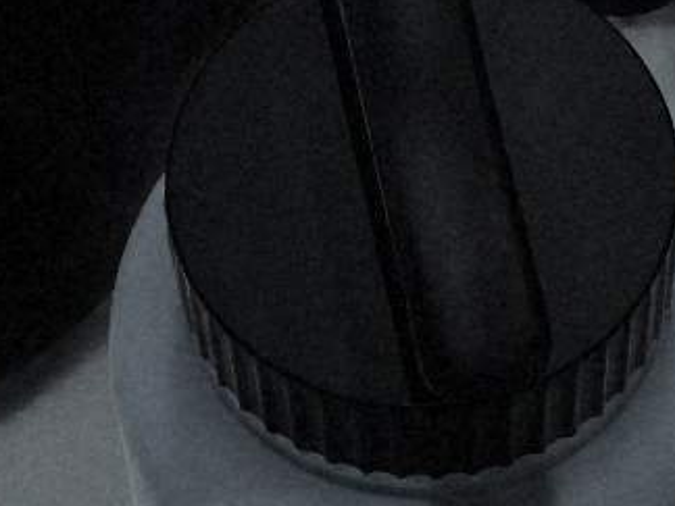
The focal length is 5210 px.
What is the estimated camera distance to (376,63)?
645 millimetres

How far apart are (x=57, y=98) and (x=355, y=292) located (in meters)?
0.19

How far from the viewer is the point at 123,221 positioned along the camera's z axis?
902 millimetres

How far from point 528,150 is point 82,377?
0.27 metres

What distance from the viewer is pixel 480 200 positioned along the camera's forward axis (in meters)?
0.64

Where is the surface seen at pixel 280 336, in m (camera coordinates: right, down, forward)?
(-0.007, 0.011, 0.680)

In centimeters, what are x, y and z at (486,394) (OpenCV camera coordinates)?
(1.9, 1.8, 67.5)

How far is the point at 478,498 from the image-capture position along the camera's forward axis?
2.305 ft

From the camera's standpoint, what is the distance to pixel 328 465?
0.70m

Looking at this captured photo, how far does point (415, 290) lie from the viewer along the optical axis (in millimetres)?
639

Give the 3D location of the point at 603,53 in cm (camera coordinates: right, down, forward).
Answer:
(3.6, -2.7, 69.7)

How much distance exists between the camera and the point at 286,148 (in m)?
0.69

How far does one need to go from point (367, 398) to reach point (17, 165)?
0.660 ft

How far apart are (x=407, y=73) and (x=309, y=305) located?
49 millimetres

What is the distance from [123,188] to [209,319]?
208 mm

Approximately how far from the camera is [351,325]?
0.68 metres

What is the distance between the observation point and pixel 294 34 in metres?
0.70
